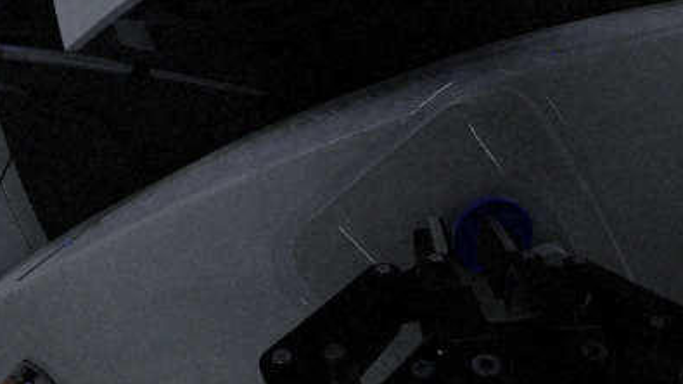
1. quick check: point (x=659, y=59) left or right of the tool tip
a) right
b) left
a)
2. What vertical correction in the tool frame aligns the tool tip with point (x=644, y=102)?
a) 6.7cm up
b) 6.7cm down
a)
3. Does the hand have to go higher or lower in its camera image to point at point (x=659, y=59)?
a) up
b) down
a)
4. How far away along the pointing direction is point (x=612, y=198) from the gripper fingertips?
1.4cm
